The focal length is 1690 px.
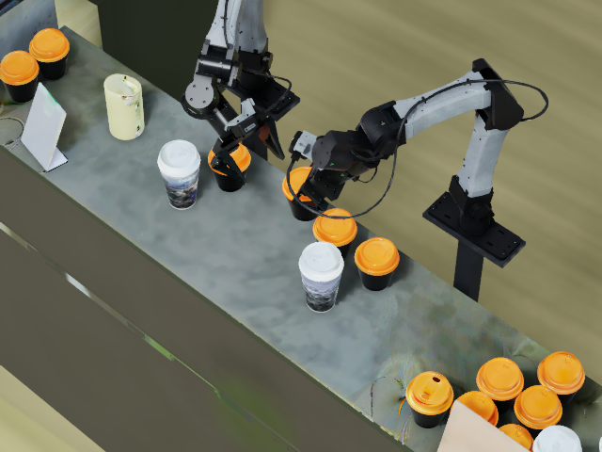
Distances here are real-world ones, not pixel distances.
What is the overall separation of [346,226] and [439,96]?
39.3cm

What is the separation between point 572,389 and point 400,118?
23.89 inches

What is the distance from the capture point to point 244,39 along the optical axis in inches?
142.07

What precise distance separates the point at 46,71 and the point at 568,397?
1.381m

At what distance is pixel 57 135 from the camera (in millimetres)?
3565

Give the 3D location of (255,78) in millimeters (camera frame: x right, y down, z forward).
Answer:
(-101, -324, 3716)

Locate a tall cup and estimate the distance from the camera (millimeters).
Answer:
(317,291), 3319 millimeters

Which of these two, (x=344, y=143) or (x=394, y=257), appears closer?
(x=344, y=143)

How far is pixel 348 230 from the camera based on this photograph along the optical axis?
133.69 inches

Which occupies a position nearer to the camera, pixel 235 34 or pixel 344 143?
pixel 344 143

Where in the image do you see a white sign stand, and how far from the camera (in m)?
[51, 116], 3.572 m

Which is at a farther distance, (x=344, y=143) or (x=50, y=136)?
(x=50, y=136)

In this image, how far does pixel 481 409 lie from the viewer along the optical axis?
3136 mm

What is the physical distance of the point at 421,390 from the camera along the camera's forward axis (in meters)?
3.164

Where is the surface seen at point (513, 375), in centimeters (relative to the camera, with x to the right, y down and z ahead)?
(40.0, 28.1, 318.2)

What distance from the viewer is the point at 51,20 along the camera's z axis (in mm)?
3867

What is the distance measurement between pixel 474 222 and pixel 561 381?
43.5cm

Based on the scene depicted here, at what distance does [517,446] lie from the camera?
119.43 inches

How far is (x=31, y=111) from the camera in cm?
362.6
